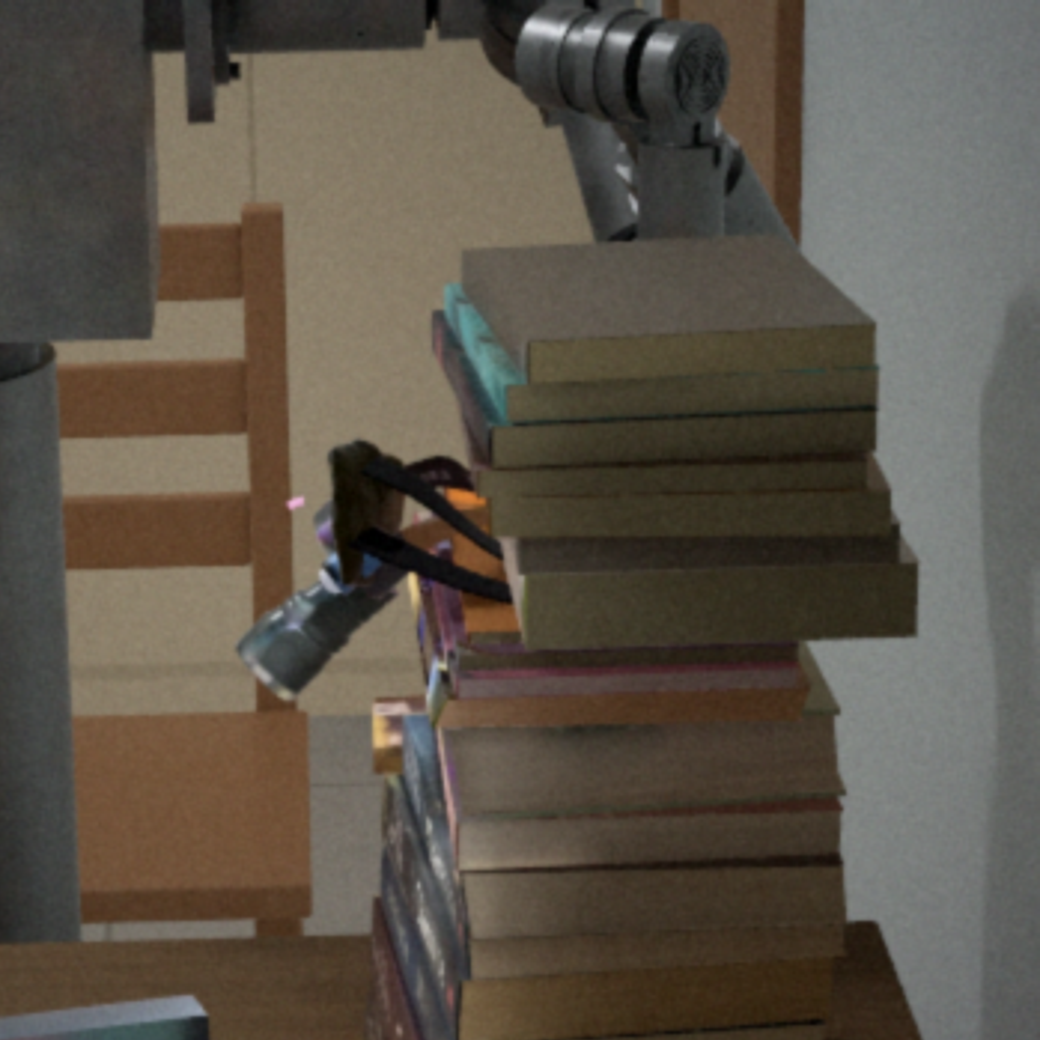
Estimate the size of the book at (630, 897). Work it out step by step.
Physical span ≈ 15.7 cm
Edge pixels: (462, 904), (842, 889)
Span in the image = sqrt((842 - 462)^2 + (904 - 889)^2) = 380 px
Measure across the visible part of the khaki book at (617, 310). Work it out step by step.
Physical span ≈ 15.1 cm
Edge pixels: (480, 317), (848, 299)
Span in the image = sqrt((848 - 480)^2 + (317 - 299)^2) = 368 px
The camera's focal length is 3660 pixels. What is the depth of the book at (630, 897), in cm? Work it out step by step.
Distance = focal length * physical span / span in the image = 3660 * 15.7 / 380 = 151.2 cm
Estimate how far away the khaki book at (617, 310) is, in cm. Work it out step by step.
Distance = focal length * physical span / span in the image = 3660 * 15.1 / 368 = 150.2 cm
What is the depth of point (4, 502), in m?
2.167
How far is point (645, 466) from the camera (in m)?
1.443
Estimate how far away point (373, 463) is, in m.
1.581
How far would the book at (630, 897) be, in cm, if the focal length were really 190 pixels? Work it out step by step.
Distance = focal length * physical span / span in the image = 190 * 15.7 / 380 = 7.8 cm
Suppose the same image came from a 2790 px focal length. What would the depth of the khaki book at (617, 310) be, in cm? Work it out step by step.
Distance = focal length * physical span / span in the image = 2790 * 15.1 / 368 = 114.5 cm
